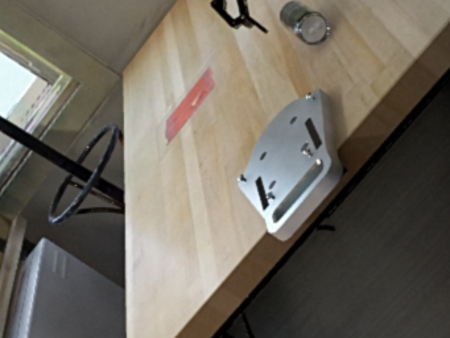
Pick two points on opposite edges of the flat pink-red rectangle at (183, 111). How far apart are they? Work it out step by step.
Physical span ≈ 21.4 cm
Edge pixels: (157, 145), (220, 66)
Span in pixels = √((220 - 157)² + (145 - 66)²) = 101 px
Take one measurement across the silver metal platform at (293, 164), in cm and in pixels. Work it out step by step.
Physical span ≈ 15.8 cm
Edge pixels: (256, 207), (332, 120)
Span in pixels = √((332 - 256)² + (207 - 120)²) = 116 px
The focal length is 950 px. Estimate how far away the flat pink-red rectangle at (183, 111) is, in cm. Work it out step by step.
Distance from the camera = focal length × physical span / span in pixels = 950 × 21.4 / 101 = 201.3 cm
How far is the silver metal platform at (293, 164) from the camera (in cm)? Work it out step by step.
Distance from the camera = focal length × physical span / span in pixels = 950 × 15.8 / 116 = 129.4 cm
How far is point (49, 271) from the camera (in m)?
2.602
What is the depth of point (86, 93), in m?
2.734
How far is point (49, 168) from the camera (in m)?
2.822
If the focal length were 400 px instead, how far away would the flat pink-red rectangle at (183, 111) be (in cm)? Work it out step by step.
Distance from the camera = focal length × physical span / span in pixels = 400 × 21.4 / 101 = 84.8 cm
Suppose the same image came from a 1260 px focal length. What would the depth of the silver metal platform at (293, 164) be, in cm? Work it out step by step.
Distance from the camera = focal length × physical span / span in pixels = 1260 × 15.8 / 116 = 171.6 cm
